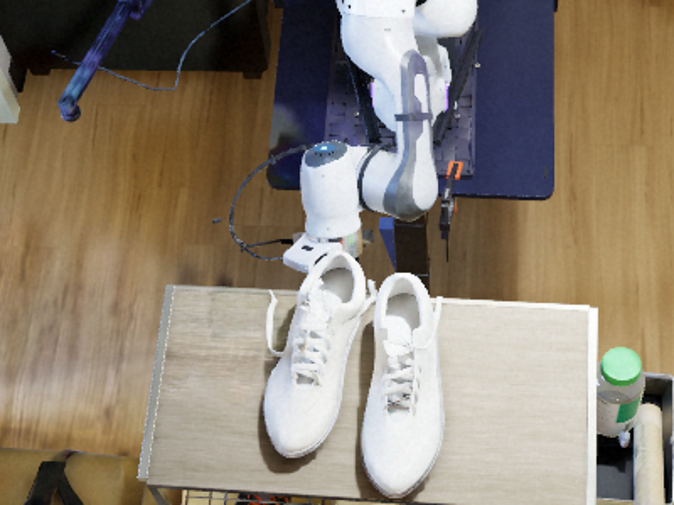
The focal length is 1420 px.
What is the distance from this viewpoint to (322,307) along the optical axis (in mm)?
1991

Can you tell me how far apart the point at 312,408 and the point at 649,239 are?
74.51 inches

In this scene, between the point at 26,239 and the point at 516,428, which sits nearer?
the point at 516,428

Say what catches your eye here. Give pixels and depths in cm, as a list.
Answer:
- metal shoe rack (216, 356): 203.1 cm
- white sneaker (329, 334): 193.1 cm
- cardboard tube (652, 436): 222.8 cm

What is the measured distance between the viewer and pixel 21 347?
3.591 m

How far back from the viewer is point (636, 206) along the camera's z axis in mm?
3662

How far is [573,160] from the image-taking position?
373.8cm

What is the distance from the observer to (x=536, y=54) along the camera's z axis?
292.8 cm

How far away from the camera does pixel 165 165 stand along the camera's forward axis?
381.6 cm

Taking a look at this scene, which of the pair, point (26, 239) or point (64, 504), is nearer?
point (64, 504)

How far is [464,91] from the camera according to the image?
288.6cm

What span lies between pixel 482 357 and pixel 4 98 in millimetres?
2184

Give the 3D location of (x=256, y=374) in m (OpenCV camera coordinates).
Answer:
(-0.114, 0.174, 2.014)

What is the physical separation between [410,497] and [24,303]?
196.4cm

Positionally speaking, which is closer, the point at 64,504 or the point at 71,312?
the point at 64,504

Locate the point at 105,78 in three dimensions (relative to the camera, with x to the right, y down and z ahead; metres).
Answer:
(-0.647, -0.487, 3.964)

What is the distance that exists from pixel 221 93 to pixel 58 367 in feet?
2.947

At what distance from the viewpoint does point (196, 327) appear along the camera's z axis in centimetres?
205.3
